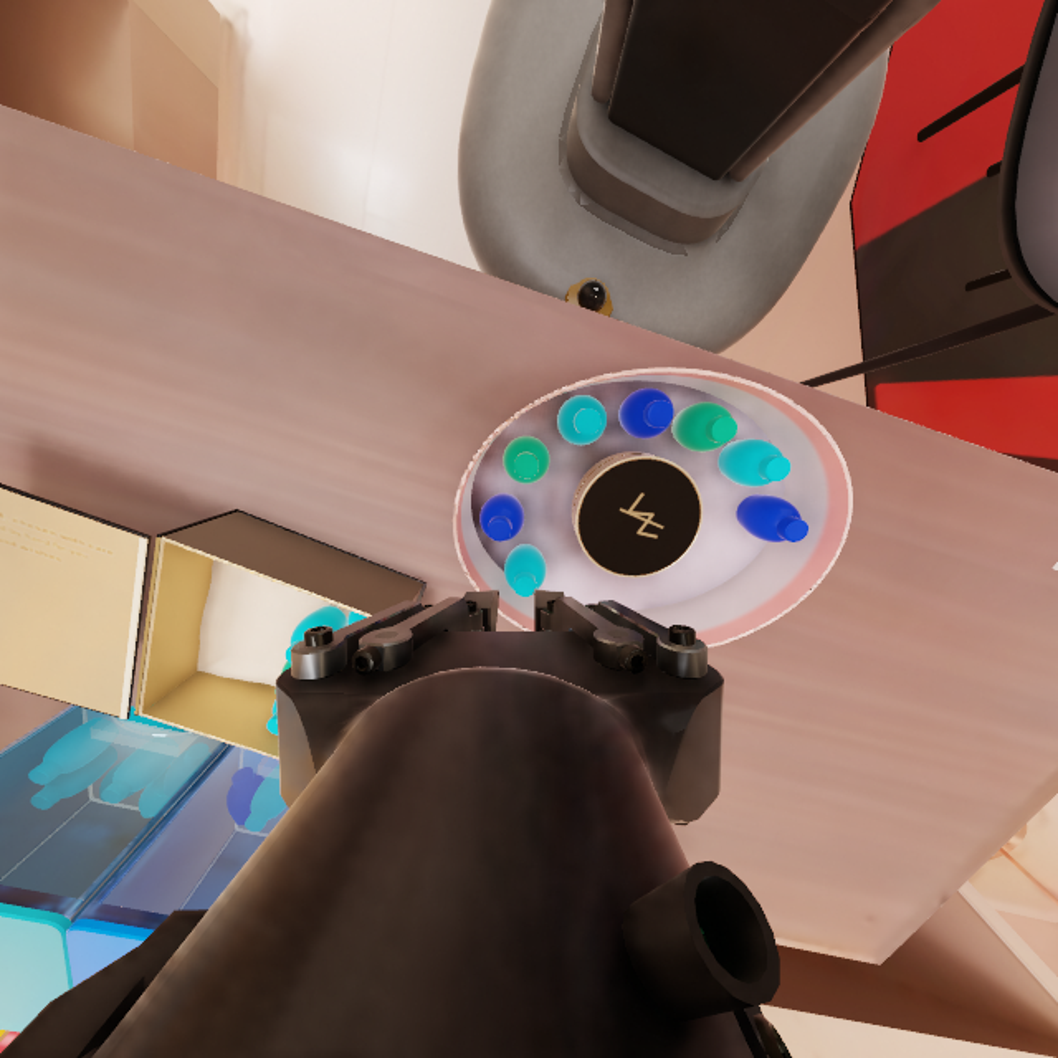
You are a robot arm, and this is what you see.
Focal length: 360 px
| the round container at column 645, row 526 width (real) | 8cm |
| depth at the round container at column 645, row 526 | 21cm |
